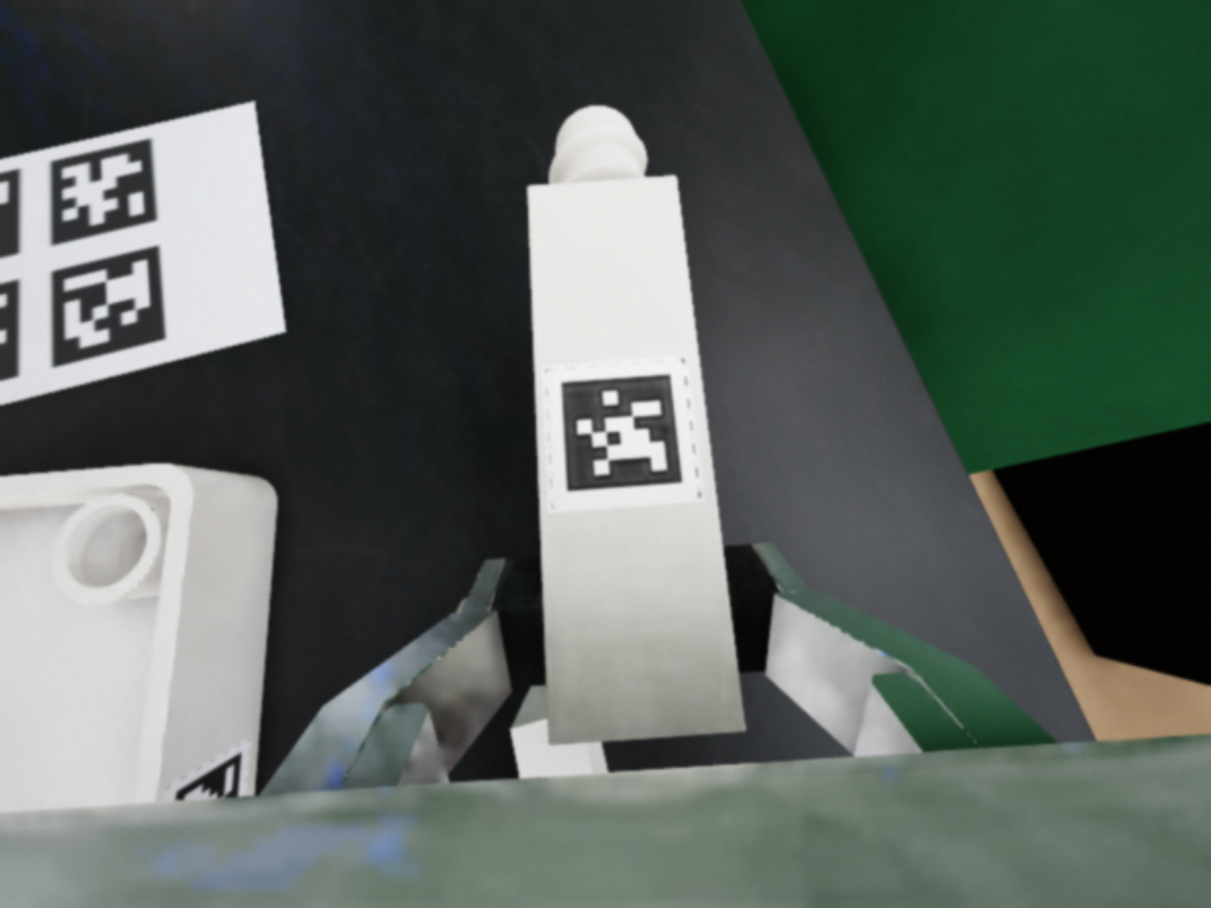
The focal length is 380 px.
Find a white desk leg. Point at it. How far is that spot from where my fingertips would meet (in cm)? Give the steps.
Where the fingertips would meet: at (629, 580), depth ≈ 8.3 cm
White desk leg: at (628, 612), depth ≈ 6.1 cm
Ahead = object depth − fingertip depth = 6.1 − 8.3 = -2.2 cm
Right of the fingertips ≈ -0.1 cm
Down from the fingertips ≈ -0.2 cm
Distance = √(ahead² + right² + down²) = √((-2.2)² + (-0.1)² + (-0.2)²) = 2.2 cm
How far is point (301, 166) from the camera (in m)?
0.18
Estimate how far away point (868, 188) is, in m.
0.45
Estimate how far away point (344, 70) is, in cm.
19.0
